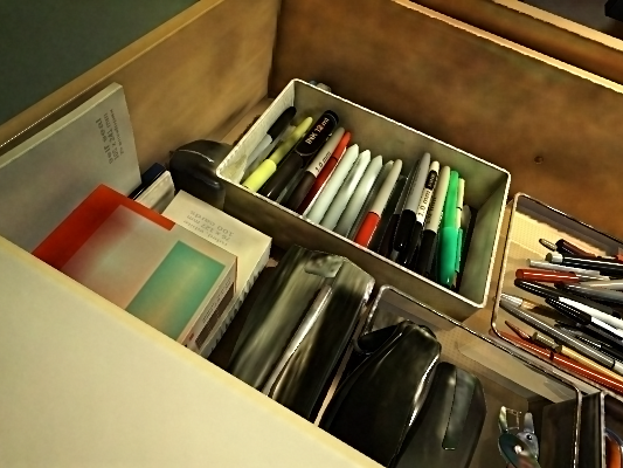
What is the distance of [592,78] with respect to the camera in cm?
30.8

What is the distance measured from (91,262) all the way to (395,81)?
319mm

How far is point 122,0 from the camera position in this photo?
261mm

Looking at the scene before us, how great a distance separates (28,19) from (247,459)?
0.885 ft

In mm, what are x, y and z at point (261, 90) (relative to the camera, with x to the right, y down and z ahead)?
(-58, -164, 419)

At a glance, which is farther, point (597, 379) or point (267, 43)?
point (267, 43)

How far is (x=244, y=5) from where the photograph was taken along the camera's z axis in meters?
0.303

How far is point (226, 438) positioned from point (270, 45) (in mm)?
399

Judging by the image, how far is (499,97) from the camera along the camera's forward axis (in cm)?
34.4

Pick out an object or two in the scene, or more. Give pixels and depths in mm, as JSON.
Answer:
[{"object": "grey marker", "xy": [421, 179], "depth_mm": 338}]

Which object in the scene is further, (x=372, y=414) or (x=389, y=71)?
(x=389, y=71)

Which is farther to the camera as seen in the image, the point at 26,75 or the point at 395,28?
the point at 395,28

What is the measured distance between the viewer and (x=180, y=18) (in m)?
0.248

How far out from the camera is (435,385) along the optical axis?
253 millimetres

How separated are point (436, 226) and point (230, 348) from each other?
0.639ft

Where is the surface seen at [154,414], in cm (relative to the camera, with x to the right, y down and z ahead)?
(-2.7, 3.1, 6.2)

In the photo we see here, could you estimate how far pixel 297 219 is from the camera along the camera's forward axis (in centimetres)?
28.1

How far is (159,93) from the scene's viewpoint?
0.253 metres
